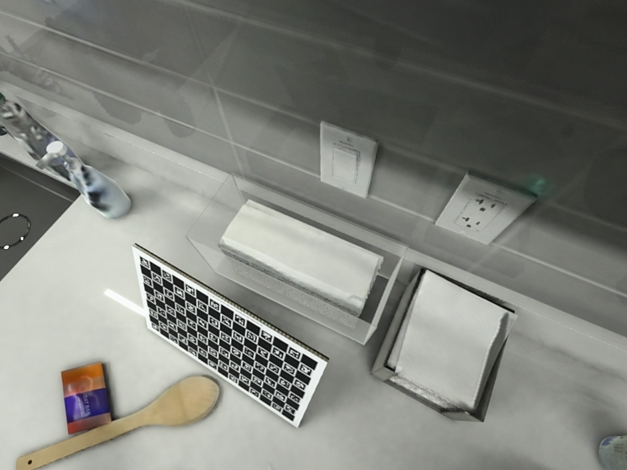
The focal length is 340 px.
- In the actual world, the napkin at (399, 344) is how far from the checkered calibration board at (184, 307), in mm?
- 315 mm
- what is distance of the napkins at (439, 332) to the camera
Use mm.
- 499 mm
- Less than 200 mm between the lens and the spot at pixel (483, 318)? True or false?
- false
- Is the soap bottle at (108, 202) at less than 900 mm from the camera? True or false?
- true
